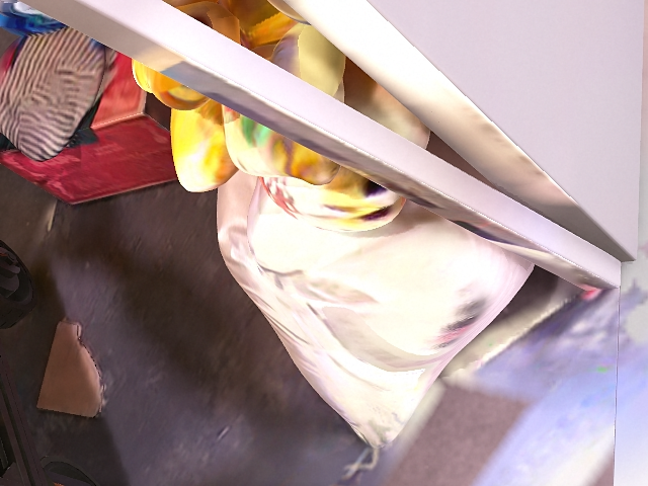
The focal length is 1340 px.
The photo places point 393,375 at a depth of 144cm.
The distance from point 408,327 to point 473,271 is 9cm.
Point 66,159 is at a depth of 179cm.
